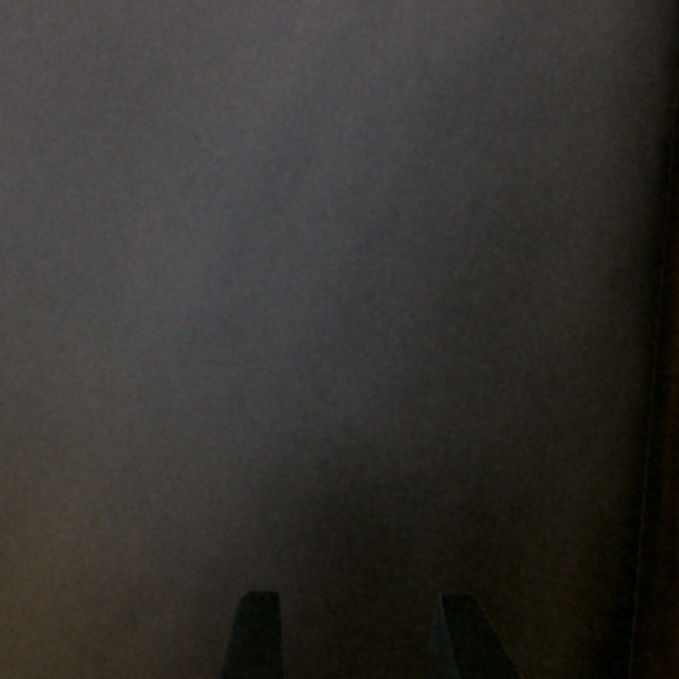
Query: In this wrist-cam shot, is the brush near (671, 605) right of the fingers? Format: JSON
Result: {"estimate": true}
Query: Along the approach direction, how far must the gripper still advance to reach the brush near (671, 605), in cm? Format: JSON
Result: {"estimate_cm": 1.8}
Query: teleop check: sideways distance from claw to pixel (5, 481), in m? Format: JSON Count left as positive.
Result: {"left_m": 0.039}
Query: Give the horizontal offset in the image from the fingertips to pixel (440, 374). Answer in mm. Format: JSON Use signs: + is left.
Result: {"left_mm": -13}
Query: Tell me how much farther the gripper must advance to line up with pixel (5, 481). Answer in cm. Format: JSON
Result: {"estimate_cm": 3.4}
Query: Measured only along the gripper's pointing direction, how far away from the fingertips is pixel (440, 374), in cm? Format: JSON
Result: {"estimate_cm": 4.0}
